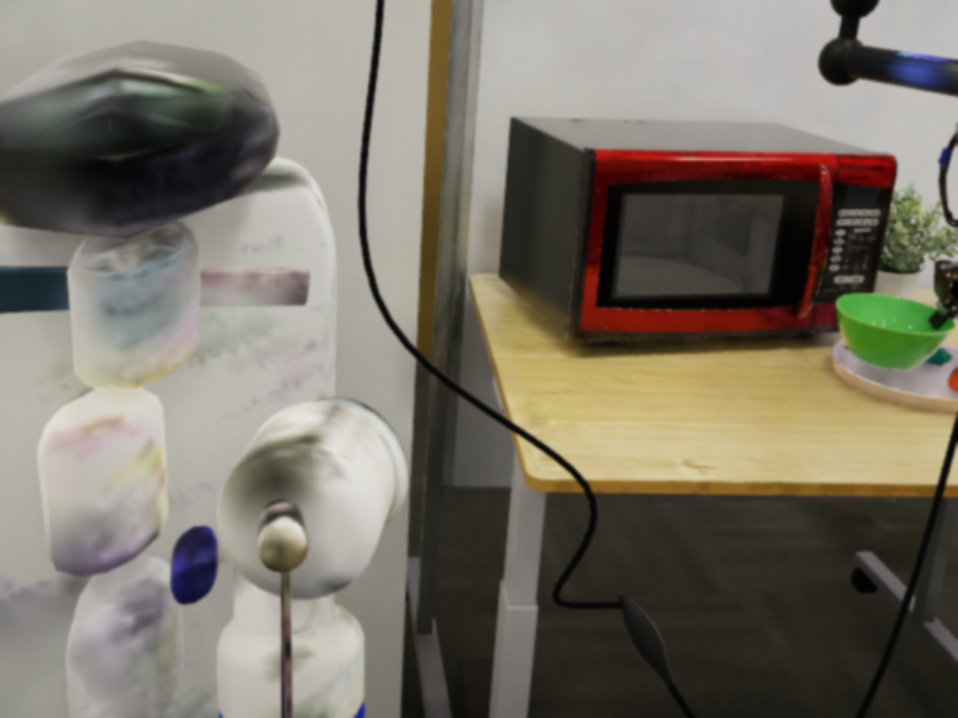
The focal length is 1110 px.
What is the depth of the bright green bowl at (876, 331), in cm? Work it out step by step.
Actual size ≈ 13.7 cm
Edge pixels: (838, 324), (944, 341)
Size in pixels = √((944 - 838)² + (341 - 324)²) = 107 px
Distance = focal length · actual size / size in pixels = 1110 · 13.7 / 107 = 142.1 cm
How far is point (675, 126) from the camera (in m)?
1.775
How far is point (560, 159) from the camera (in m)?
1.560
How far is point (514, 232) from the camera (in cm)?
176.5
